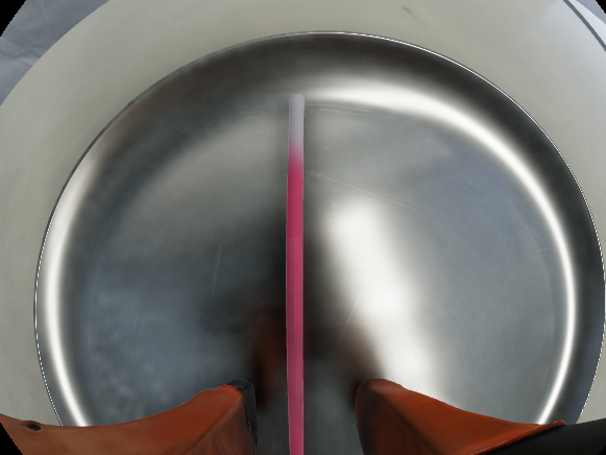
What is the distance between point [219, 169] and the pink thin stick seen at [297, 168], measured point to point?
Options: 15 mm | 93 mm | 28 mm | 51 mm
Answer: 28 mm
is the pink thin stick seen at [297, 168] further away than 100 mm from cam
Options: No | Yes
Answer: No
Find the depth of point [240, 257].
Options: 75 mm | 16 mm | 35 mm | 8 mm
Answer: 75 mm
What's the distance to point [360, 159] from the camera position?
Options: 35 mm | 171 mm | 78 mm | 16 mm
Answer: 78 mm
